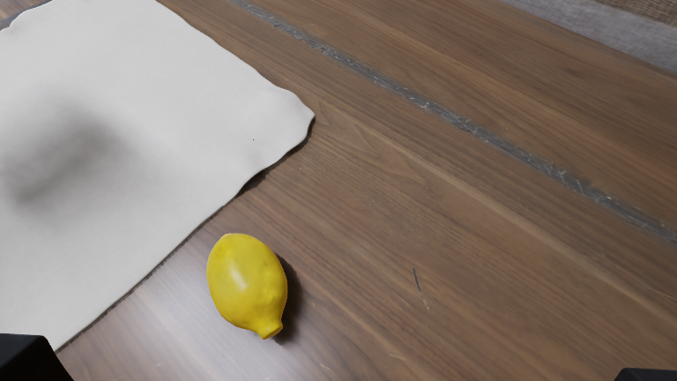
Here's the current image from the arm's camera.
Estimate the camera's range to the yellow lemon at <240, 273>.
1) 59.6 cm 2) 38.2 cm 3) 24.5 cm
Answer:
3
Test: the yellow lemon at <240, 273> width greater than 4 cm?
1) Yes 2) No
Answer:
1
